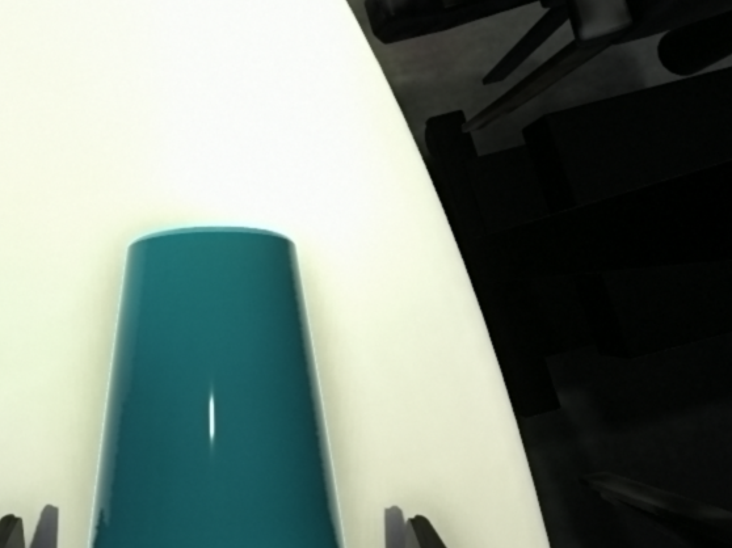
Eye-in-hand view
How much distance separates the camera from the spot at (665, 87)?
Depth: 112.0 centimetres.
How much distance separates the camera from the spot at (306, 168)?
Depth: 12.1 centimetres.
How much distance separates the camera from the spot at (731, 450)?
Depth: 132.7 centimetres.
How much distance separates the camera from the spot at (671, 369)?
Depth: 131.5 centimetres.
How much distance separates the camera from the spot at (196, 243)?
Depth: 8.6 centimetres.
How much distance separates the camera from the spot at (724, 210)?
Depth: 58.0 centimetres.
